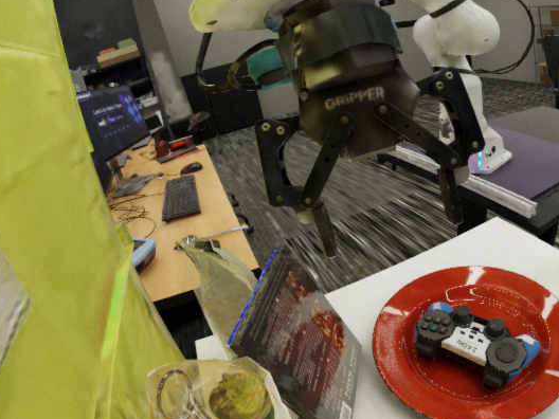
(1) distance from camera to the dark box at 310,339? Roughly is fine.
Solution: The scene depth at the dark box at 310,339 is 31 cm.
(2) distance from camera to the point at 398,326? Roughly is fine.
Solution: The scene depth at the point at 398,326 is 39 cm.
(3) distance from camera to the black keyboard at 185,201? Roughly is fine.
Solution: The scene depth at the black keyboard at 185,201 is 109 cm.
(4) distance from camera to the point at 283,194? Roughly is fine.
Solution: The scene depth at the point at 283,194 is 22 cm.
